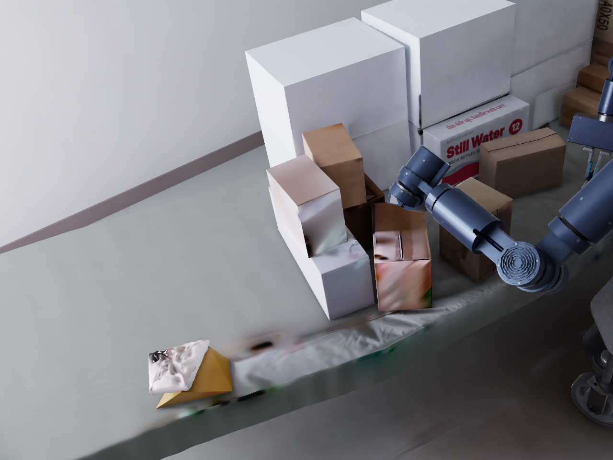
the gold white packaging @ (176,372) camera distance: 4.5 ft
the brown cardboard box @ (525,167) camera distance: 5.8 ft
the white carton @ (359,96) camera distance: 5.7 ft
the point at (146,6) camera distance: 8.5 ft
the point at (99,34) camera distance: 8.4 ft
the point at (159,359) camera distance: 4.6 ft
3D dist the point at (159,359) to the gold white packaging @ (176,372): 0.2 ft
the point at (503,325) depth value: 6.9 ft
